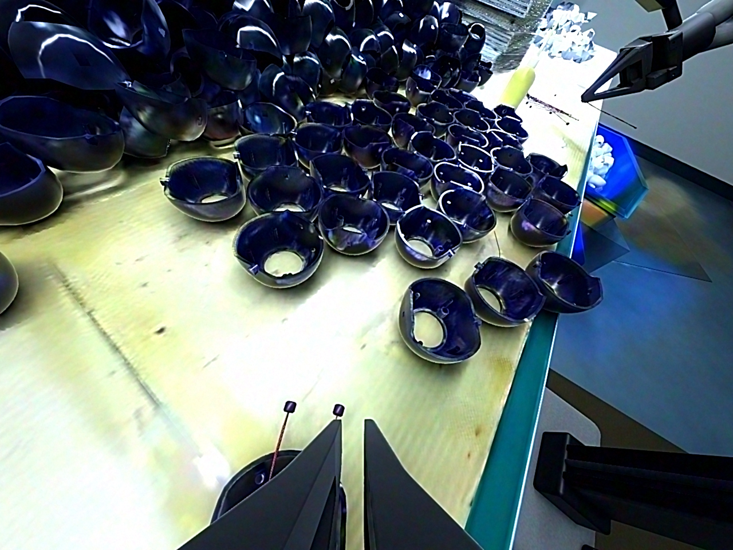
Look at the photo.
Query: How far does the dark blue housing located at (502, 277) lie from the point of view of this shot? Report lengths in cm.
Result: I'd estimate 23.1 cm.
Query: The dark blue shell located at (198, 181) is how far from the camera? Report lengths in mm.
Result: 223 mm, roughly.
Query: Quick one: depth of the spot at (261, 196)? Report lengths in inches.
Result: 8.9 in, roughly.
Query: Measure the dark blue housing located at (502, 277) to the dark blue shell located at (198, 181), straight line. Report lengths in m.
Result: Best guess: 0.315 m.
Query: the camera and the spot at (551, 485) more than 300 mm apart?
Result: Yes.
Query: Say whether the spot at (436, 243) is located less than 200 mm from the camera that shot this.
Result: No.
